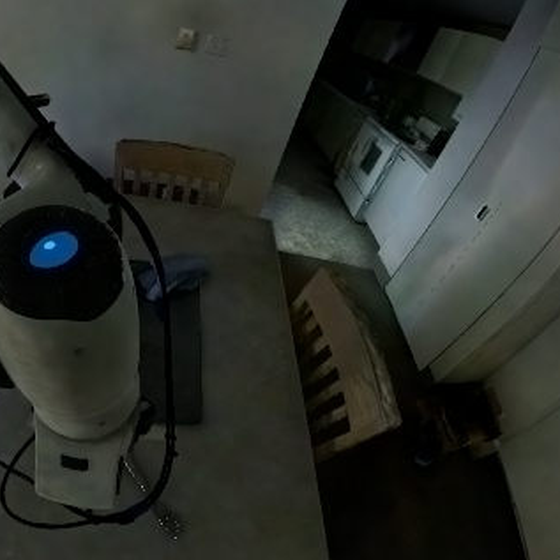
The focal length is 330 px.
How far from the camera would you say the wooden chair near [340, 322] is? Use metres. In camera coordinates, the wooden chair near [340, 322] has a depth of 0.73 meters.
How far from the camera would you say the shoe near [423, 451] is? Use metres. In camera coordinates, the shoe near [423, 451] has a depth of 1.43 meters.
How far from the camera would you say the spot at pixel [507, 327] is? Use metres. In camera coordinates, the spot at pixel [507, 327] has a depth of 1.41 meters.
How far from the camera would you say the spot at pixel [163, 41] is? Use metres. In camera coordinates, the spot at pixel [163, 41] has a depth of 1.25 meters.
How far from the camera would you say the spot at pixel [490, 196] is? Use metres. In camera coordinates, the spot at pixel [490, 196] has a depth of 1.55 meters.
